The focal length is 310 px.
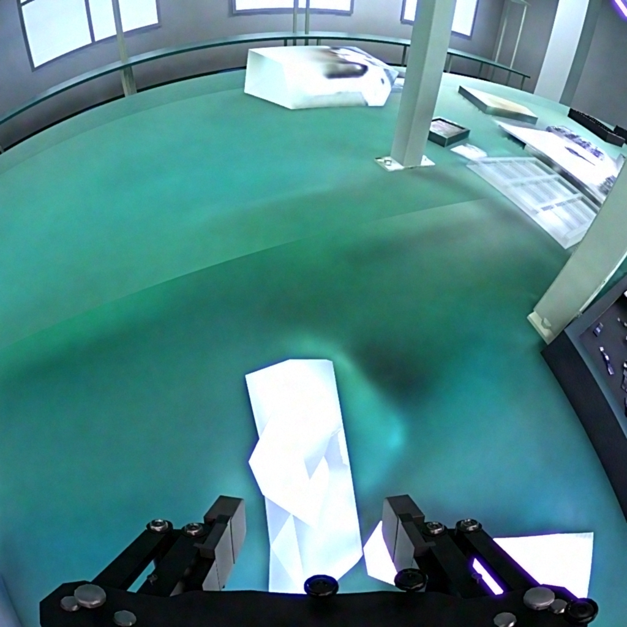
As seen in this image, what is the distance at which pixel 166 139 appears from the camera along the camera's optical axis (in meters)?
0.470

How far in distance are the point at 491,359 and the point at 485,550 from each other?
8.29 inches

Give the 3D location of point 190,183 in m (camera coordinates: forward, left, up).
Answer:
(0.370, 0.163, 0.172)

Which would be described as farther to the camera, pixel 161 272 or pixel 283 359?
pixel 161 272

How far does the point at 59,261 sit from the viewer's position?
11.17 inches

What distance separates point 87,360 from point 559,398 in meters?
0.406

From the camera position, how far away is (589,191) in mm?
442

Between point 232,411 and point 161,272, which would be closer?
point 232,411

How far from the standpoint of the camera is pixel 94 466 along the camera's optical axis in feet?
0.548

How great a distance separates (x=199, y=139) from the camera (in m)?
0.462

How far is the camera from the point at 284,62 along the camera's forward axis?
49.2 centimetres

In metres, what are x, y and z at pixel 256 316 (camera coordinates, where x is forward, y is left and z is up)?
(0.248, 0.045, -0.003)

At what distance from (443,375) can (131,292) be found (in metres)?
0.280

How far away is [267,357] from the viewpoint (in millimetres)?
227

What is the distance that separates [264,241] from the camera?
0.989 feet

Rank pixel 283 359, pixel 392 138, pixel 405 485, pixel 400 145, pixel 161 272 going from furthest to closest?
pixel 392 138, pixel 400 145, pixel 161 272, pixel 283 359, pixel 405 485

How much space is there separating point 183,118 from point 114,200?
322mm

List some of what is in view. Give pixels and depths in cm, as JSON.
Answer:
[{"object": "folded white paper", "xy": [317, 530], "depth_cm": 15.2}, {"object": "large white sheet", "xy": [573, 165], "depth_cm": 50.7}, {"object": "large white block", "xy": [321, 76], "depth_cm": 51.7}]
